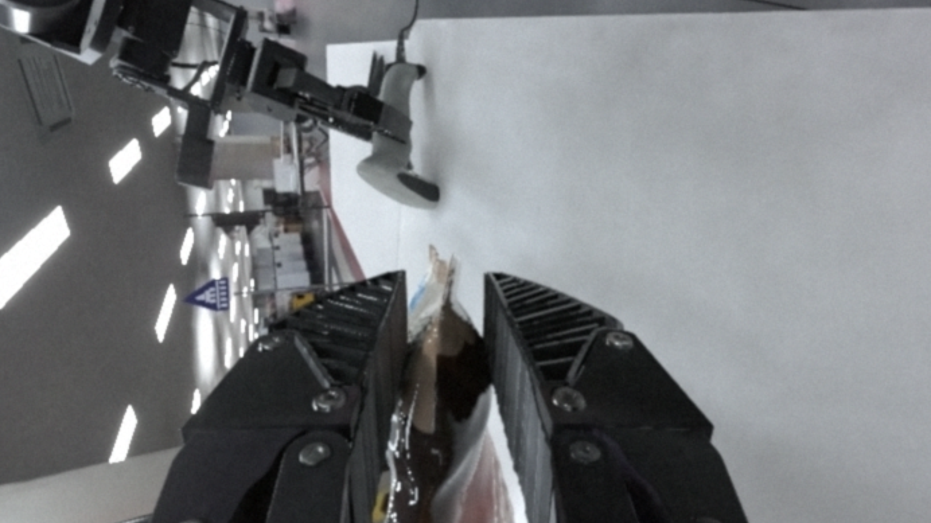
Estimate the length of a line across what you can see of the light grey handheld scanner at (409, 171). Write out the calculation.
Actual size ≈ 8.4 cm
Endpoints: (371, 153), (438, 185)
Size in pixels = √((438 − 371)² + (185 − 153)²) = 74 px
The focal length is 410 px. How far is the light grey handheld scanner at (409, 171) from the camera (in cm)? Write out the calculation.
Depth = focal length × actual size ÷ size in pixels = 410 × 8.4 ÷ 74 = 46.5 cm
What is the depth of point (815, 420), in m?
0.154
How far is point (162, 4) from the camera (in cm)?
37.0
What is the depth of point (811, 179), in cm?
14.9
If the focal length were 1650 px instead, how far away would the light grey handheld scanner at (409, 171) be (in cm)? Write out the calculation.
Depth = focal length × actual size ÷ size in pixels = 1650 × 8.4 ÷ 74 = 187.3 cm
